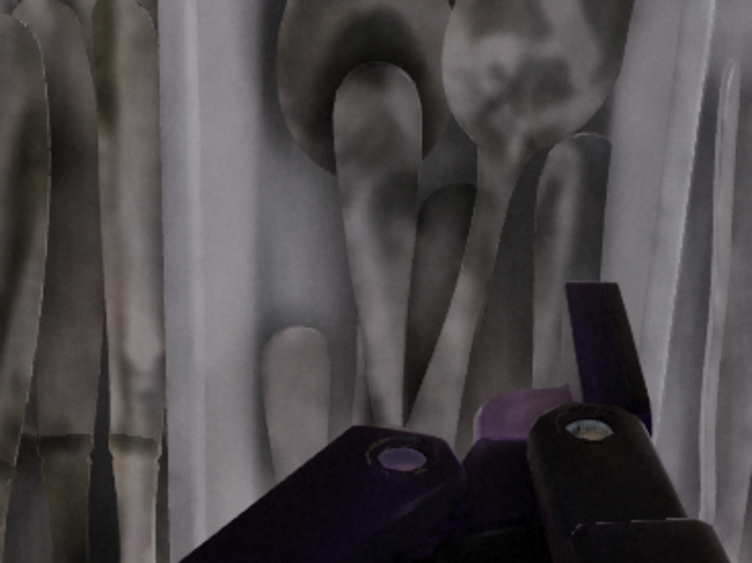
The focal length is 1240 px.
> left/right distance from the fingertips to the knife at (13, 111)
Use centimetres. Format: JSON Use signs: + is right.
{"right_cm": -12.6}
> To grab the spoon at (515, 80), do I steer left or right? Format: JSON
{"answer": "left"}
> Where do I need to move, side to side and up and down, to be pointing at the utensil at (724, 109) in centimetres? Format: JSON Use signs: + is right and up.
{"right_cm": 1.8, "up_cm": 1.0}
> Is point (80, 549) leftward or rightward of the gripper? Format: JSON
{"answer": "left"}
> Looking at the image, how far left or right of the fingertips is point (419, 385) in centimetres? Format: JSON Use signs: + is right.
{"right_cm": -4.4}
> Tell me how much farther the gripper must advance to line up with the spoon at (515, 80). Use centimetres. Format: JSON
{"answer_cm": 10.3}
> In the wrist camera's image, what's the vertical gap between the knife at (13, 111) and the gripper's pointing direction in centimetres? Format: JSON Use signs: + is up.
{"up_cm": 0.8}
> The utensil at (724, 109) — how far ahead of the fingertips along the approach axis in centimetres? Format: JSON
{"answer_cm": 8.6}
